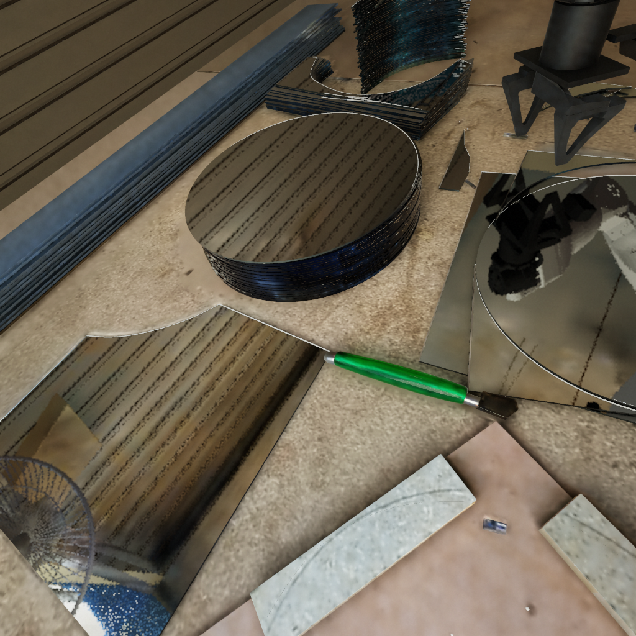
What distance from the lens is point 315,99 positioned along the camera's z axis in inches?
27.44

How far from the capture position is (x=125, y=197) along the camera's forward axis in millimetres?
631

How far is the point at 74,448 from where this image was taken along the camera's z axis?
0.404m

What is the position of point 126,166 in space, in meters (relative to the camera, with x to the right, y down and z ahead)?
(-0.326, -0.258, 0.646)

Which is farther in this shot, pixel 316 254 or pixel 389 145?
pixel 389 145

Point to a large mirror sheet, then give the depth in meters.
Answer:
(94, 446), 0.400 meters

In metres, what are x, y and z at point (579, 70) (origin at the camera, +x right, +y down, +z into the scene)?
(0.271, -0.257, 0.393)

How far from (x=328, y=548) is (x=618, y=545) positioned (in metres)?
0.196

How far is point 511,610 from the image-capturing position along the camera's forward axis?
0.255m

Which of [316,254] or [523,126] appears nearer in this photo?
[316,254]

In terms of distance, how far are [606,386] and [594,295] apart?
0.324 ft

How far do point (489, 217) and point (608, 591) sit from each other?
0.377 m

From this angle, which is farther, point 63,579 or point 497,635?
point 63,579

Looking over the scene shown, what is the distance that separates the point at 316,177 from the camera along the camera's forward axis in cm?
48.6

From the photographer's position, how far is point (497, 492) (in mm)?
297

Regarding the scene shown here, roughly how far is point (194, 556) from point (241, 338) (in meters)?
0.216

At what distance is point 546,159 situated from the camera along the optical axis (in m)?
0.509

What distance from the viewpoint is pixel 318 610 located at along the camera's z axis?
0.267 metres
